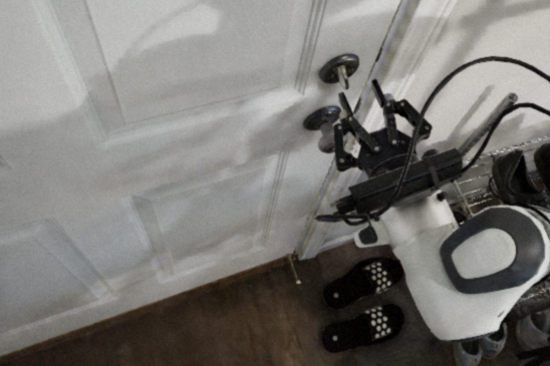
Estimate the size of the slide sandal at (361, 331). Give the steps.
Actual size ≈ 28.0 cm
Edges: (323, 345), (404, 316)
Size in pixels = √((404 - 323)² + (345 - 316)²) = 86 px
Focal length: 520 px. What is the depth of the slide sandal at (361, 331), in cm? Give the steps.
Depth = focal length × actual size / size in pixels = 520 × 28.0 / 86 = 169.3 cm
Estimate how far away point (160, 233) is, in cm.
106.3
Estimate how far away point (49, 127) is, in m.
0.618
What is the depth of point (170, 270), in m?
1.328
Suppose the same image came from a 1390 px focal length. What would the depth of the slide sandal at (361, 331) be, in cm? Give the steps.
Depth = focal length × actual size / size in pixels = 1390 × 28.0 / 86 = 452.6 cm
